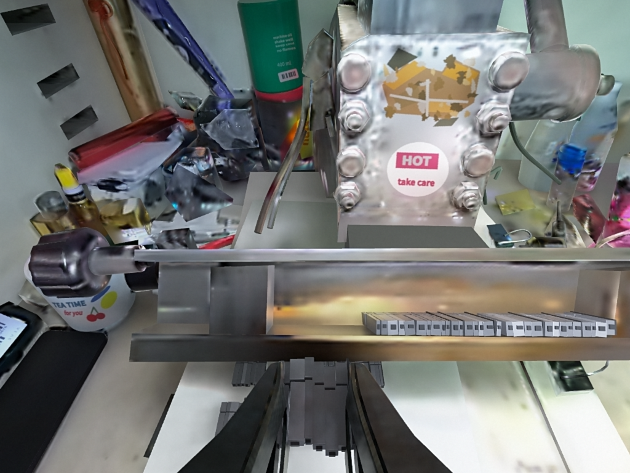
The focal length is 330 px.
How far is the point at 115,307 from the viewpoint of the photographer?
404 millimetres

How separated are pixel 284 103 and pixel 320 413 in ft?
1.745

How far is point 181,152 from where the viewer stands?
554 mm

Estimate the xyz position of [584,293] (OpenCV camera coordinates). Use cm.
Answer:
(12.1, 2.6, 15.0)

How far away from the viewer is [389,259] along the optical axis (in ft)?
0.441

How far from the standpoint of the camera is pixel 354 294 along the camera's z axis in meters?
0.155

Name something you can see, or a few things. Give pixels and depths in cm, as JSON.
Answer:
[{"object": "grey rectangular bar", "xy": [307, 415], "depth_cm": 9.3}, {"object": "dark knob", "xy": [52, 269], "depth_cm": 13.4}]

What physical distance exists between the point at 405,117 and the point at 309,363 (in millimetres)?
112

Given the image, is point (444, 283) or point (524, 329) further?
point (444, 283)

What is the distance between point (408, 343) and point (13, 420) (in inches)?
15.98

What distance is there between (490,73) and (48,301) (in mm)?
456

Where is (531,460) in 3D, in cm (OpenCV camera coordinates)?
(13.9, 14.4, 21.4)

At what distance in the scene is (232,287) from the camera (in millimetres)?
135

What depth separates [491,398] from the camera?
24.3 centimetres

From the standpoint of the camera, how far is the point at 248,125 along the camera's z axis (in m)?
0.537

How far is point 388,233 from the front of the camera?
0.179 meters

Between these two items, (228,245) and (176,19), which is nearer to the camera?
(228,245)

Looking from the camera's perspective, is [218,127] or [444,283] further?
[218,127]
